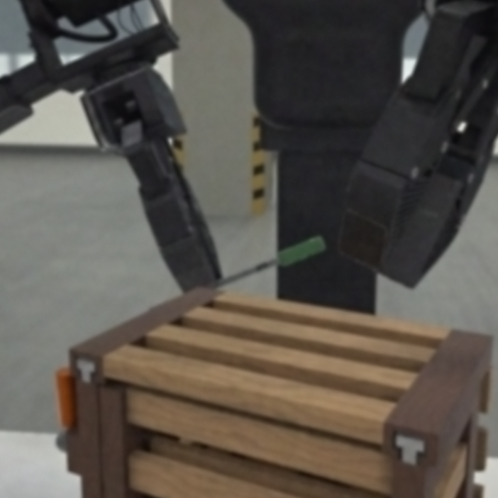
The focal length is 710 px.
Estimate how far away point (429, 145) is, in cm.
31.2
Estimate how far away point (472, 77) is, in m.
0.330
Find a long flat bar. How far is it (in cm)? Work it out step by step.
Pixel: (284, 260)
Endpoints: (217, 284), (323, 242)
Size in pixels = √((323 − 217)² + (284 − 242)²) = 114 px
Physical size ≈ 8.4 cm
Depth = focal length × physical size ÷ size in pixels = 710 × 8.4 ÷ 114 = 52.3 cm
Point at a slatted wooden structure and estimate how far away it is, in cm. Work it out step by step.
Pixel: (312, 347)
Endpoints: (88, 339), (470, 402)
Size in pixels = √((470 − 88)² + (402 − 339)²) = 387 px
Physical size ≈ 17.0 cm
Depth = focal length × physical size ÷ size in pixels = 710 × 17.0 ÷ 387 = 31.2 cm
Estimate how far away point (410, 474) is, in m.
0.249
